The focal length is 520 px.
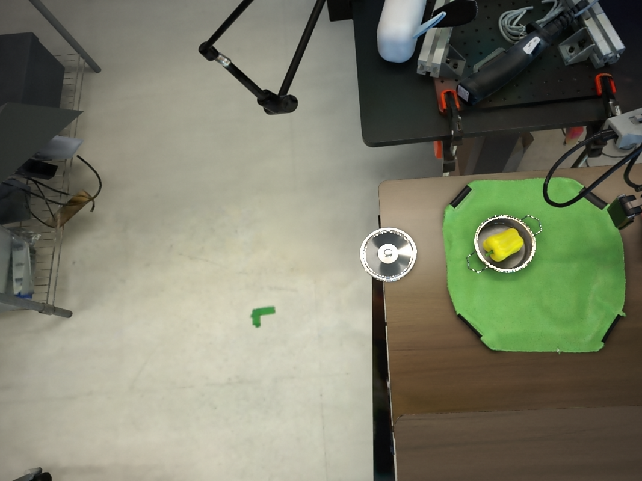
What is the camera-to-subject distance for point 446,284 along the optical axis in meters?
0.88

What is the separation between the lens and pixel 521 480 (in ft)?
2.18

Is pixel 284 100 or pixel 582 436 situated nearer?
pixel 582 436

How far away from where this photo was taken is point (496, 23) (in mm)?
954

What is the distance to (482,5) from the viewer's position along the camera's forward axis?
96.9 centimetres

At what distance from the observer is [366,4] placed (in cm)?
101.6

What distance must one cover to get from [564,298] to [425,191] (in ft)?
0.96

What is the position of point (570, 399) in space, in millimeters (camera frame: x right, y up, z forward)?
(391, -249, 801)

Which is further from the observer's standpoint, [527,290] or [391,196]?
[391,196]

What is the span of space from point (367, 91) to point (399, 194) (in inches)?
7.94

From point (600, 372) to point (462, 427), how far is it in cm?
28.0

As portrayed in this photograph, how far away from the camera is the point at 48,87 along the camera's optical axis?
174.1 cm

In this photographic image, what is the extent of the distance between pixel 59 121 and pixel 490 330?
3.992ft

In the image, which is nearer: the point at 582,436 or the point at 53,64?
the point at 582,436

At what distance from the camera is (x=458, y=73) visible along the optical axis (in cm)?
92.5

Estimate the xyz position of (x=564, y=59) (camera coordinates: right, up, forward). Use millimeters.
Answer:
(431, 321, 908)

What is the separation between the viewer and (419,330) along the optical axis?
33.89 inches
